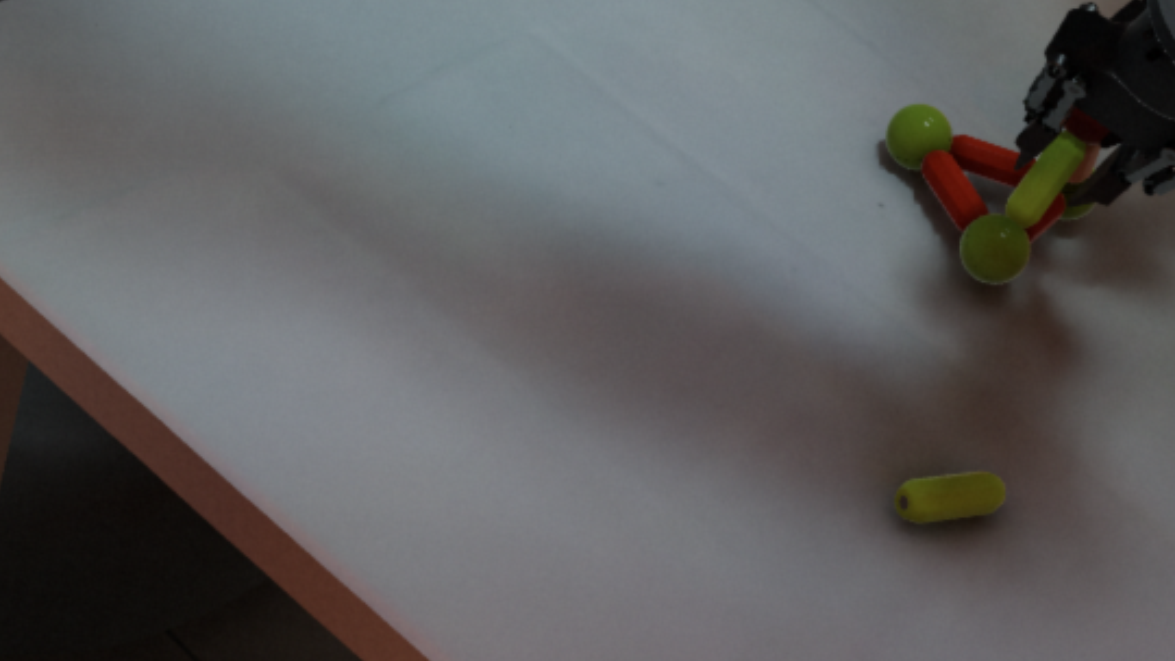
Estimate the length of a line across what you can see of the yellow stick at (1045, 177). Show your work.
Physical size ≈ 5.1 cm
Edges: (1014, 221), (1076, 137)
Apparent size = √((1076 − 1014)² + (221 − 137)²) = 104 px
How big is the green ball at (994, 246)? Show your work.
Physical size ≈ 3.4 cm
Edges: (994, 213), (994, 284)
Apparent size = 284 − 213 = 71 px
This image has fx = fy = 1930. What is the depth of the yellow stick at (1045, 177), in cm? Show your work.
Depth = focal length × physical size ÷ apparent size = 1930 × 5.1 ÷ 104 = 94.6 cm
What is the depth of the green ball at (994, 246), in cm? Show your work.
Depth = focal length × physical size ÷ apparent size = 1930 × 3.4 ÷ 71 = 92.4 cm
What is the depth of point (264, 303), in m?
0.76
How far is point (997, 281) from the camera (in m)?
0.94
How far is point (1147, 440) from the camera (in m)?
0.92
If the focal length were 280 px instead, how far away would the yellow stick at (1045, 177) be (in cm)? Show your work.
Depth = focal length × physical size ÷ apparent size = 280 × 5.1 ÷ 104 = 13.7 cm
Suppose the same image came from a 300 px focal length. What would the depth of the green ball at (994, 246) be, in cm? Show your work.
Depth = focal length × physical size ÷ apparent size = 300 × 3.4 ÷ 71 = 14.4 cm
